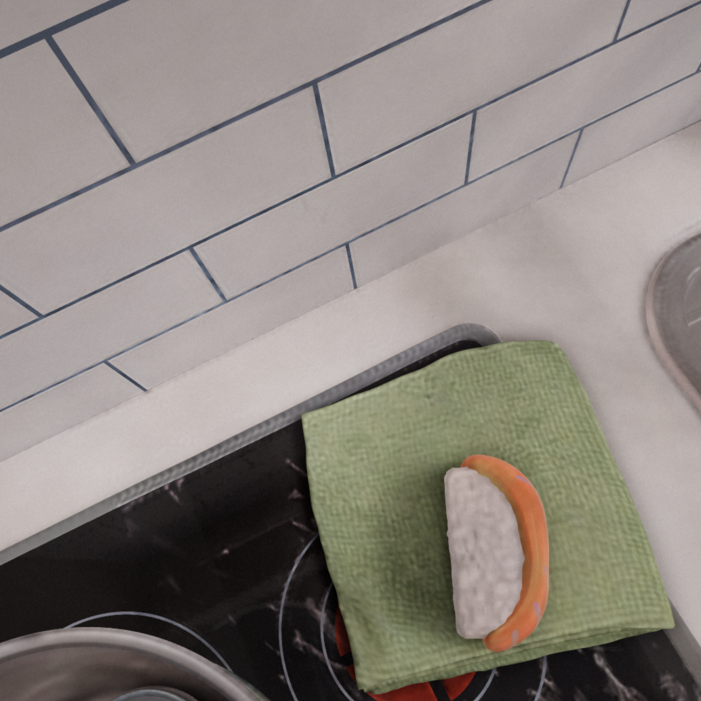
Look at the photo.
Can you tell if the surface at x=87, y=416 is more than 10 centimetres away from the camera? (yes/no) yes
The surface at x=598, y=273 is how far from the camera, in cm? 24.3 centimetres
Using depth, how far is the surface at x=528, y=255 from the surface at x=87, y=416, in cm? 19.8 centimetres
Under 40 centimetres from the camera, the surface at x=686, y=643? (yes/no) yes
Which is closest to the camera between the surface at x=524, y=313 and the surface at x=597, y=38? the surface at x=597, y=38
